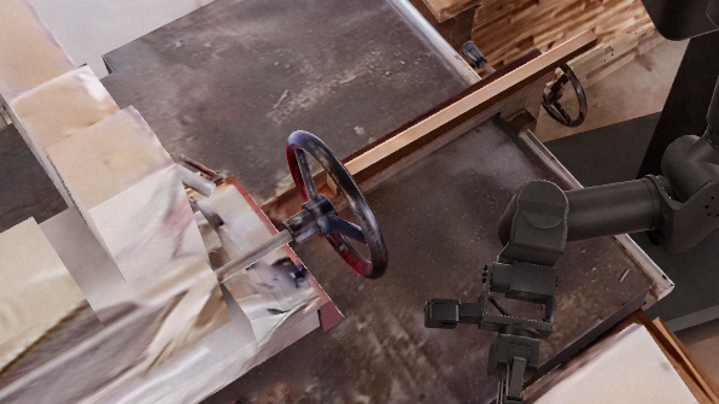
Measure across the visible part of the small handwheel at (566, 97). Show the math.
Actual span ≈ 8.7 cm
Edges: (552, 83), (586, 117)
Span in the image = √((586 - 552)² + (117 - 83)²) = 48 px
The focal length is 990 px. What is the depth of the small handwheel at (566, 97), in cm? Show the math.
Depth = focal length · actual span / span in the image = 990 · 8.7 / 48 = 179.4 cm
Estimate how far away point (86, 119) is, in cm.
117.6
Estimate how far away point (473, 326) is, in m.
1.473
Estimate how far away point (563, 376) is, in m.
1.327
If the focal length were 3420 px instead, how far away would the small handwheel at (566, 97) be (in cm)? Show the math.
Depth = focal length · actual span / span in the image = 3420 · 8.7 / 48 = 619.9 cm
